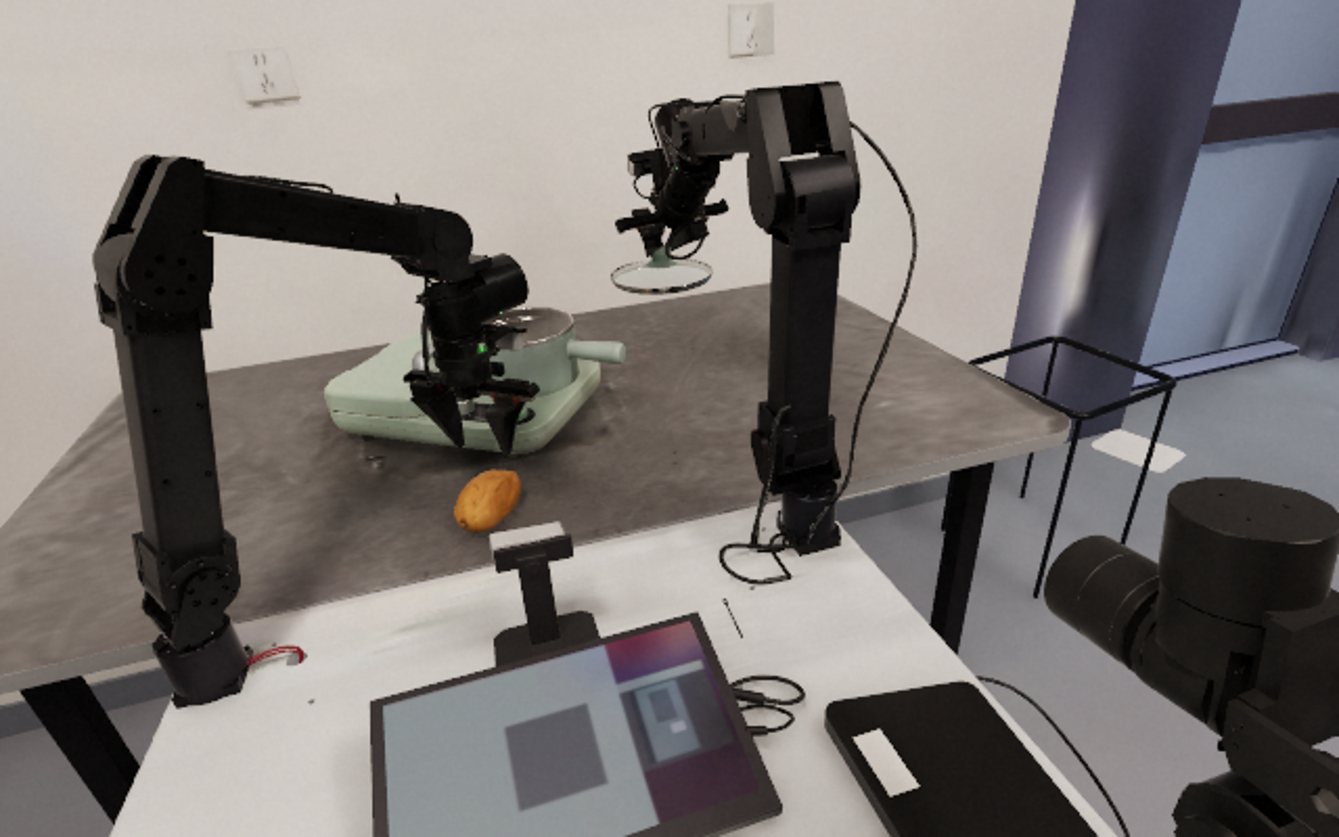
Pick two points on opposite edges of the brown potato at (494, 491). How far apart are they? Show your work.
Real size: about 9.2 cm
Opposite edges: (460, 526), (514, 472)
Size in the image = sqrt((514 - 460)^2 + (526 - 472)^2) = 76 px
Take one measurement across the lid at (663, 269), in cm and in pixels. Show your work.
Real size: about 14.7 cm
Opposite edges: (617, 269), (713, 269)
Size in the image = 713 - 617 = 96 px
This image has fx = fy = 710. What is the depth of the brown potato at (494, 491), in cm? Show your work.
Distance from the camera = focal length * real size / size in the image = 710 * 9.2 / 76 = 85.9 cm
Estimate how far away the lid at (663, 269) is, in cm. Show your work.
Distance from the camera = focal length * real size / size in the image = 710 * 14.7 / 96 = 108.7 cm
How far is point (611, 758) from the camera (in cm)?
52.4
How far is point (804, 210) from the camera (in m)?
0.616
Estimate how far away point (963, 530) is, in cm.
111.6
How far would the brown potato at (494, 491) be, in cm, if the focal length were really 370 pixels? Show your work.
Distance from the camera = focal length * real size / size in the image = 370 * 9.2 / 76 = 44.8 cm
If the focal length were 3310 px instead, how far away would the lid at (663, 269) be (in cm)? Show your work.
Distance from the camera = focal length * real size / size in the image = 3310 * 14.7 / 96 = 506.8 cm
